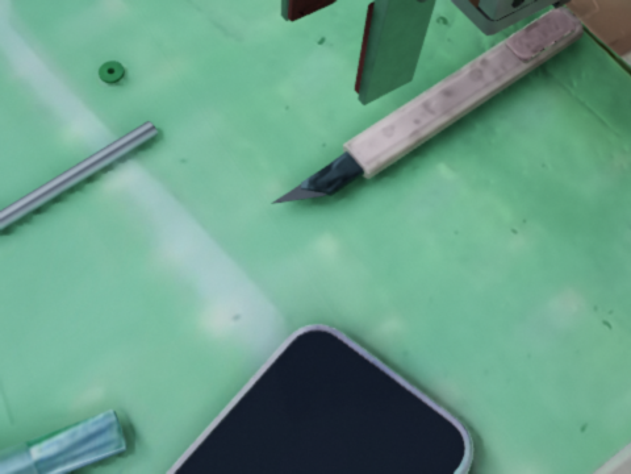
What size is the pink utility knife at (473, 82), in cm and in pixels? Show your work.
Actual span ≈ 13.6 cm
Edges: (298, 199), (575, 15)
Span in the image = √((575 − 298)² + (199 − 15)²) = 333 px
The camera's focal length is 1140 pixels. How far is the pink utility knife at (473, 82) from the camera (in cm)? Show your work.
Depth = focal length × actual span / span in the image = 1140 × 13.6 / 333 = 46.6 cm
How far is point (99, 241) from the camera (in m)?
0.426
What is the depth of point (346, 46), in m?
0.470
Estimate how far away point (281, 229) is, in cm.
43.1
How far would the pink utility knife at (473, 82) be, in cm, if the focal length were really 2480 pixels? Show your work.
Depth = focal length × actual span / span in the image = 2480 × 13.6 / 333 = 101.3 cm
